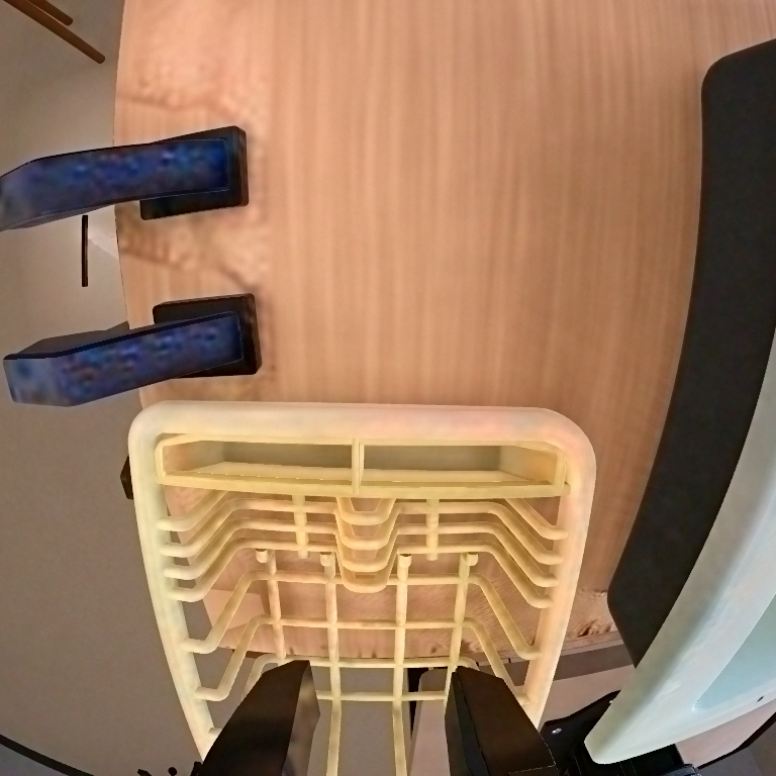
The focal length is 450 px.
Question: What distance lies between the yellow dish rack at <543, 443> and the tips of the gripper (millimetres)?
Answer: 79

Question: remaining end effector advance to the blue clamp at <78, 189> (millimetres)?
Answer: 15

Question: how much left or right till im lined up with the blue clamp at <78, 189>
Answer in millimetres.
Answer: left by 76

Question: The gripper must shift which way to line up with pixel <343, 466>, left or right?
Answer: left

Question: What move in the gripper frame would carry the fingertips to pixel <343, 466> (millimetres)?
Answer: left by 13, then up by 40, then forward by 63

